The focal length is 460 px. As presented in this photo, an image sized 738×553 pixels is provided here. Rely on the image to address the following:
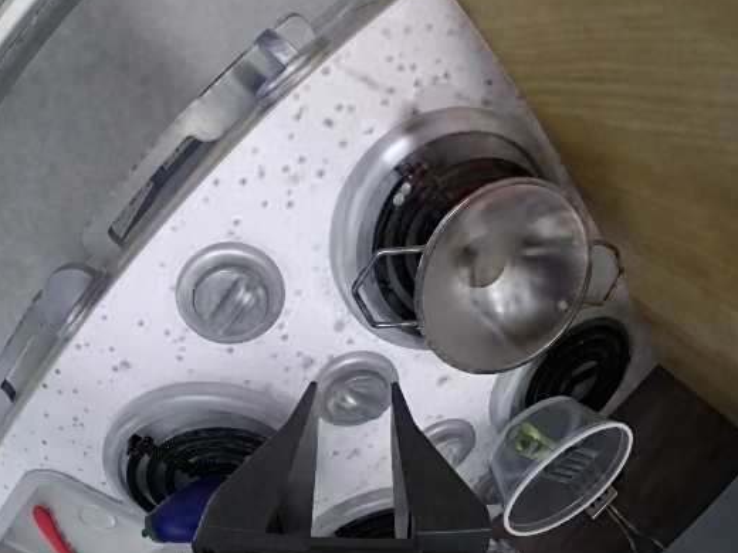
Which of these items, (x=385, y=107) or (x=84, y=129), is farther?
(x=84, y=129)

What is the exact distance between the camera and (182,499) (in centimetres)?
21.8

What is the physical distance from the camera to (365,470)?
0.991 ft

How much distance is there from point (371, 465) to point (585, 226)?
21.0 centimetres

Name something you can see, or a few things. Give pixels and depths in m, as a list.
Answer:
- stove knob (236,308): 0.200 m
- silver metal pot (515,260): 0.234 m
- clear plastic tub (520,457): 0.267 m

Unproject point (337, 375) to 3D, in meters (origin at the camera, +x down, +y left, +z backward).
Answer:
(0.055, 0.018, -0.251)

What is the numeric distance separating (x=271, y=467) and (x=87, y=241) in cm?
26.7

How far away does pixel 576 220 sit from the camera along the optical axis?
0.674ft

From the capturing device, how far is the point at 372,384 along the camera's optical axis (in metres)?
0.254

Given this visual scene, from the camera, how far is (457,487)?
0.402 ft

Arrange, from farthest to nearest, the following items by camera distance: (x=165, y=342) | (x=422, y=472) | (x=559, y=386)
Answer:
1. (x=559, y=386)
2. (x=165, y=342)
3. (x=422, y=472)

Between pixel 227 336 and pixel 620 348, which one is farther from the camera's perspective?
pixel 620 348

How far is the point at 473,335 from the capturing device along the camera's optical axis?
23.0 cm

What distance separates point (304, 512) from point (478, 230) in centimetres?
15.1

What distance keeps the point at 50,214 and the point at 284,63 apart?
719 mm

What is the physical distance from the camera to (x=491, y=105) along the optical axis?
21.7 centimetres

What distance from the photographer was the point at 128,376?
22.0 cm

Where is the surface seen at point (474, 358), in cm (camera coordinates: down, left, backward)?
(4.1, -5.2, -22.2)
